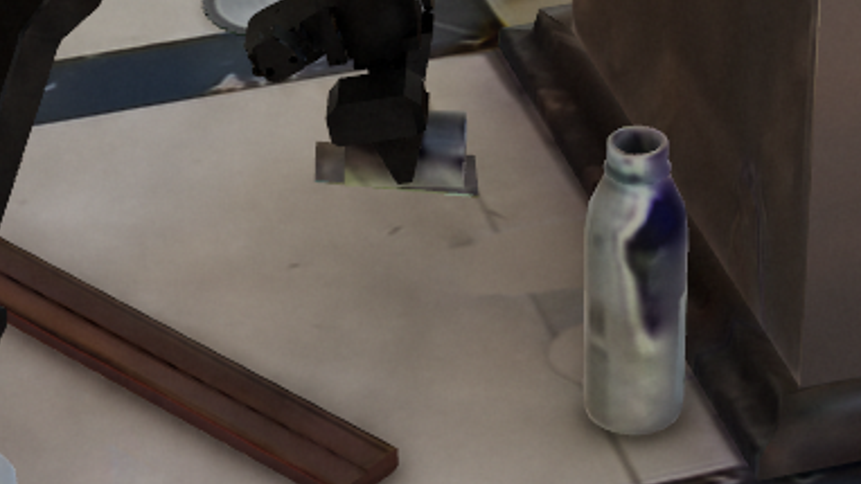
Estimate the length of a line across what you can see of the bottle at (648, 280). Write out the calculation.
Real size: about 6.2 cm
Endpoints: (584, 280), (687, 280)
Size in pixels = 687 - 584 = 103 px
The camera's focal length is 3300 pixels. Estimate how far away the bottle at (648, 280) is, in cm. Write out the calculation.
Depth = focal length * real size / size in pixels = 3300 * 6.2 / 103 = 198.6 cm
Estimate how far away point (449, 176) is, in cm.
217.6
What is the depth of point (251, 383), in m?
2.068
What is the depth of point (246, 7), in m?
2.493
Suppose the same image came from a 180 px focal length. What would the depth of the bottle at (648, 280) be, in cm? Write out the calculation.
Depth = focal length * real size / size in pixels = 180 * 6.2 / 103 = 10.8 cm
